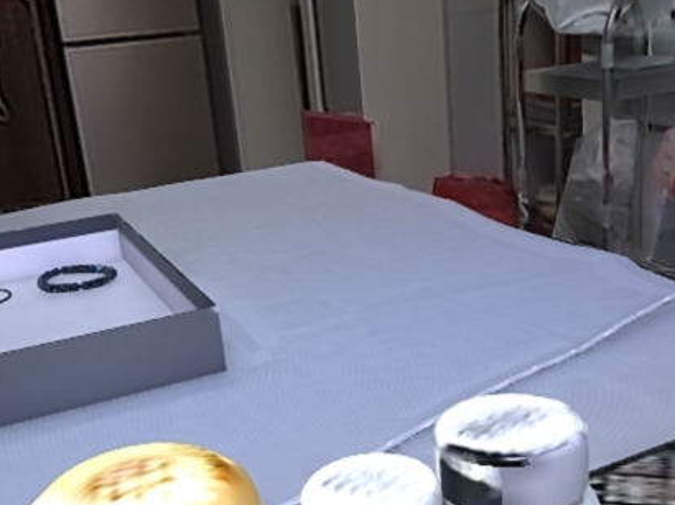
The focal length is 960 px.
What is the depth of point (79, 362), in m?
0.552
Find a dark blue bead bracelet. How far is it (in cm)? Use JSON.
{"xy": [46, 288], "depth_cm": 76.7}
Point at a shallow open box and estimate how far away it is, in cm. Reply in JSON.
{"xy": [86, 359], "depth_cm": 55.3}
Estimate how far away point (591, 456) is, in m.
0.462
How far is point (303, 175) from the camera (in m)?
1.155
